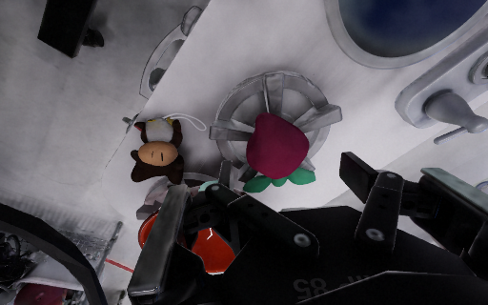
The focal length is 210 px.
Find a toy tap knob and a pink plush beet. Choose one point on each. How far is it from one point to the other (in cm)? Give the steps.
Toy tap knob: pixel (455, 113), depth ≈ 19.5 cm
Pink plush beet: pixel (275, 154), depth ≈ 18.6 cm
Gap in the image plane ≈ 17.3 cm
Depth gap = 19.5 - 18.6 = 0.9 cm
Total distance = √(gap in the image plane² + depth gap²) = √(17.3² + 0.9²) = 17.3 cm
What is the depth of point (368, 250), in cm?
7.0
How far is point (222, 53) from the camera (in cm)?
18.9
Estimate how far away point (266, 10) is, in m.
0.172
